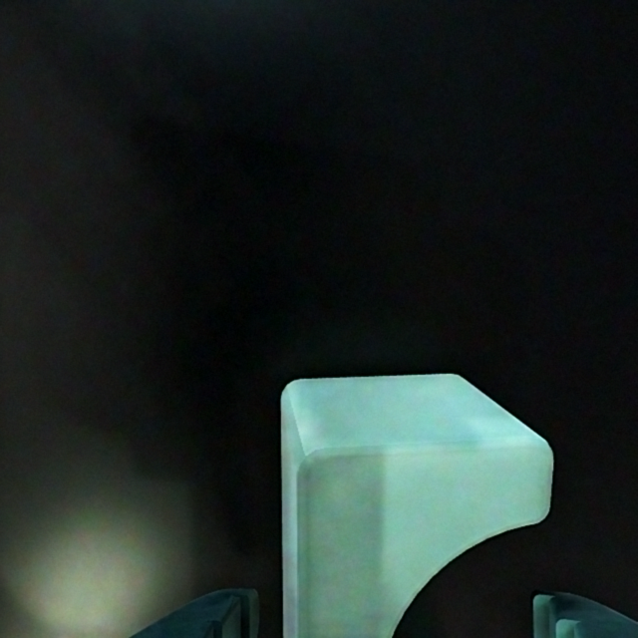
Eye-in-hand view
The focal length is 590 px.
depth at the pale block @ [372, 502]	63 mm
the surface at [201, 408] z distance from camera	88 mm
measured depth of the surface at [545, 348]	94 mm
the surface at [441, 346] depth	92 mm
